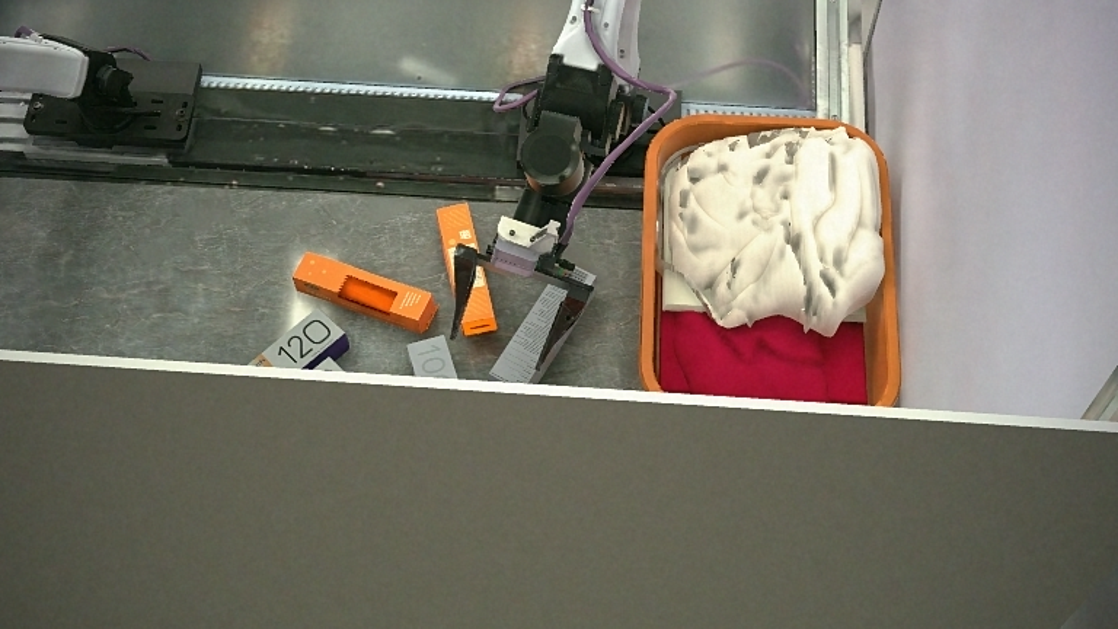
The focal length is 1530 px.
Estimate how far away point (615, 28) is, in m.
1.502
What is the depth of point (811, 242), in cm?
159.7
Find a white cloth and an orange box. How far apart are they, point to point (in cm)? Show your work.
White cloth: at (786, 213), depth: about 162.8 cm
Orange box: at (316, 277), depth: about 175.2 cm
Offset across the image: about 52.3 cm
Depth offset = 175.2 - 162.8 = 12.4 cm
Straight-line distance = sqrt(offset across the image^2 + depth offset^2) = sqrt(52.3^2 + 12.4^2) = 53.7 cm
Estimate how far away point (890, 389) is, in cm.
153.9
